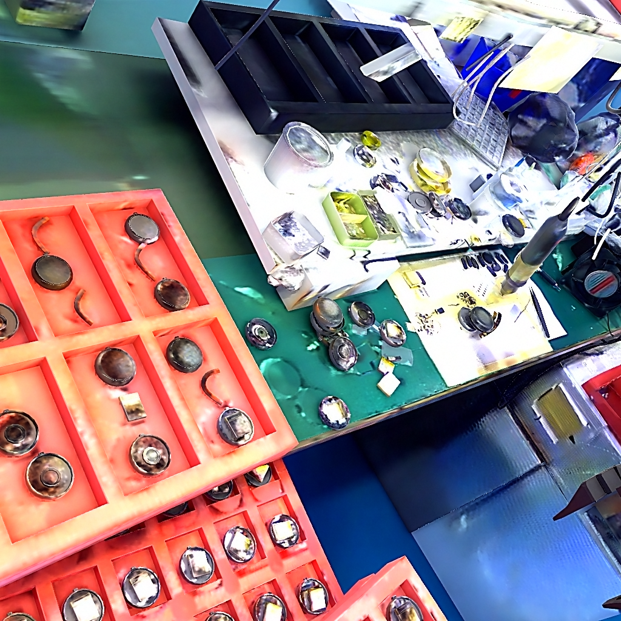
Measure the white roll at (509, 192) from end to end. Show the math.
Physical span: about 5.3 cm
Edges: (499, 180), (519, 204)
Span in the image = sqrt((519 - 499)^2 + (204 - 180)^2) = 31 px
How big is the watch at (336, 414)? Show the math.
Physical span: about 4.6 cm
Edges: (321, 400), (347, 425)
Span in the image = sqrt((347 - 321)^2 + (425 - 400)^2) = 36 px
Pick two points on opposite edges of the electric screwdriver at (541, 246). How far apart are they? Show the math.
Physical span: about 3.7 cm
Edges: (531, 239), (549, 253)
Span in the image = sqrt((549 - 531)^2 + (253 - 239)^2) = 23 px
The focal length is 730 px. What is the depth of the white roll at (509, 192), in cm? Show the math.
Depth = focal length * physical span / span in the image = 730 * 5.3 / 31 = 124.8 cm
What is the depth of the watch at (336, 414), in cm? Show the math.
Depth = focal length * physical span / span in the image = 730 * 4.6 / 36 = 93.3 cm
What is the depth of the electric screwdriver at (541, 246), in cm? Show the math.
Depth = focal length * physical span / span in the image = 730 * 3.7 / 23 = 117.4 cm
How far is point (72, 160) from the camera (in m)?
0.934
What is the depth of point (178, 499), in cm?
72.3
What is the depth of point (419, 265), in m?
1.235
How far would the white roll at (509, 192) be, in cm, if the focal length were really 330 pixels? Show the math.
Depth = focal length * physical span / span in the image = 330 * 5.3 / 31 = 56.4 cm
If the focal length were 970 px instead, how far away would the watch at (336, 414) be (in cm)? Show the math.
Depth = focal length * physical span / span in the image = 970 * 4.6 / 36 = 123.9 cm
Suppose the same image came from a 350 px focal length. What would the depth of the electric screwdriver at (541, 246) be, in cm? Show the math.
Depth = focal length * physical span / span in the image = 350 * 3.7 / 23 = 56.3 cm
